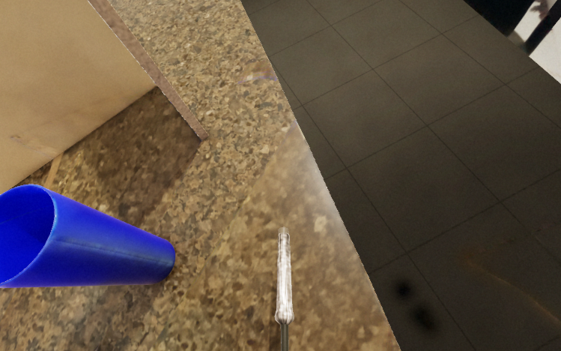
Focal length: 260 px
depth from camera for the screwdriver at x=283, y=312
0.173 metres

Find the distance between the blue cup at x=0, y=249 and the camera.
0.176 metres

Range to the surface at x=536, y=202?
1.089 metres

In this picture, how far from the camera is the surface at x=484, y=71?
1.393 metres

